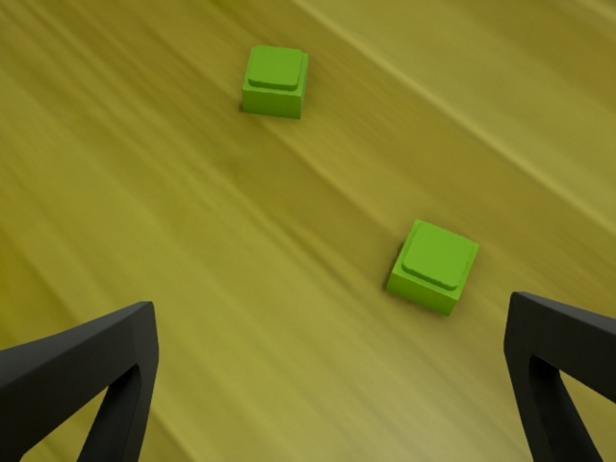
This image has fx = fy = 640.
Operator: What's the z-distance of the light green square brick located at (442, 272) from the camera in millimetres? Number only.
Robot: 284
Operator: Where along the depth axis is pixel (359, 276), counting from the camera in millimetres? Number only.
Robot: 309
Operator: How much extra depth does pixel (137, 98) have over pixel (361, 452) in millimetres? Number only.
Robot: 91
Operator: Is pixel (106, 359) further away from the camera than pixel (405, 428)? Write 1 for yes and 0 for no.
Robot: 0
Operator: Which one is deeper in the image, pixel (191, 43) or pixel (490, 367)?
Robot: pixel (191, 43)
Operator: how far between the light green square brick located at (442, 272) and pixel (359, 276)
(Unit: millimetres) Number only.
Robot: 42
